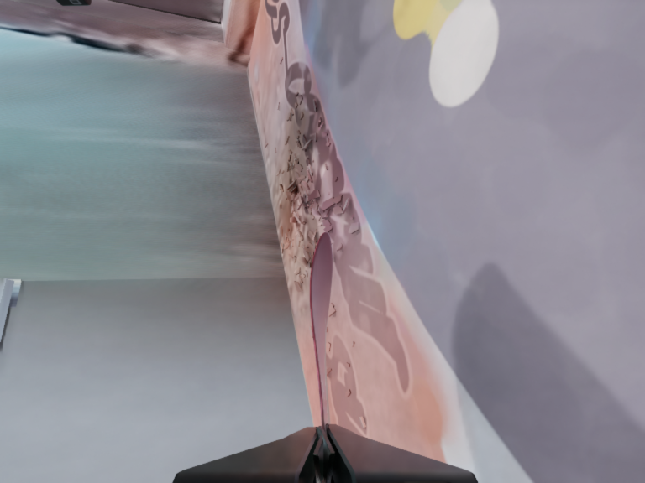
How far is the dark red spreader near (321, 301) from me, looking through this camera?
21.2cm.

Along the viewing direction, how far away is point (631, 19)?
18.6cm.

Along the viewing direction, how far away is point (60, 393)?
47.5cm.

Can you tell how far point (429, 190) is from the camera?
31.9cm.

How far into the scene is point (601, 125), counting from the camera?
19.7cm.

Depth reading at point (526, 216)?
23.6cm.

